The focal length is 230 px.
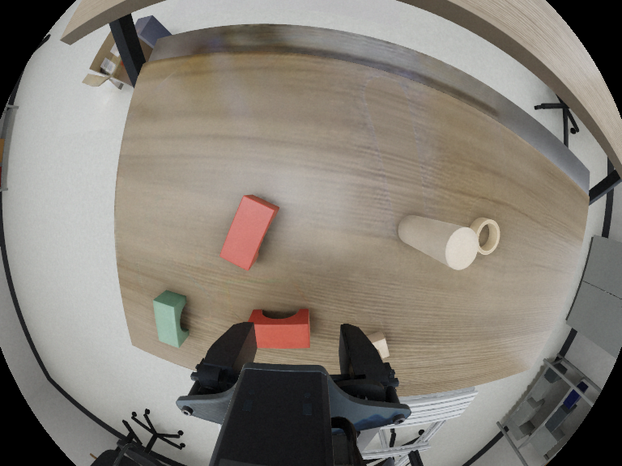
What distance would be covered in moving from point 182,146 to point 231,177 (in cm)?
6.8

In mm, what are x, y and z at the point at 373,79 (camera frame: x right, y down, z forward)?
(64, -156, 189)

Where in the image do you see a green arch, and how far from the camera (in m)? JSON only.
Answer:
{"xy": [167, 327], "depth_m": 0.208}

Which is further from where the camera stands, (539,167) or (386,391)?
(539,167)

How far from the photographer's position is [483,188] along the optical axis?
0.683 feet

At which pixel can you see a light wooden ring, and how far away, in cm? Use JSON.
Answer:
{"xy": [481, 221], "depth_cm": 20.4}

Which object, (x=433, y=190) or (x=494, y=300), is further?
(x=494, y=300)

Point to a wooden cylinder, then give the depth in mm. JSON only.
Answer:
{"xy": [455, 248], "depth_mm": 128}

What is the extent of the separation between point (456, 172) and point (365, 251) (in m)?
0.13

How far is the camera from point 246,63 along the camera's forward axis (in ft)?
0.61

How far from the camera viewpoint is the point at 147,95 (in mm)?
188

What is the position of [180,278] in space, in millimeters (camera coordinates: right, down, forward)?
(-150, 53, 229)

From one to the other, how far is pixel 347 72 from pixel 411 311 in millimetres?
270

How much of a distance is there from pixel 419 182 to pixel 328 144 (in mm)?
99

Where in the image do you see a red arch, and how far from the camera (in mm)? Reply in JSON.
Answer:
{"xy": [288, 332], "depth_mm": 205}

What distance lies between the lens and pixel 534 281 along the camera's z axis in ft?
0.76

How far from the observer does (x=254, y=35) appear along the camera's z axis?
180mm

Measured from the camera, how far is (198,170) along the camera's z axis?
0.21 metres

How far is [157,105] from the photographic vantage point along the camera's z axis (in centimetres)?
19.1

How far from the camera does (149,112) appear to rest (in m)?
0.19

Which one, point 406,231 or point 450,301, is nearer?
point 406,231
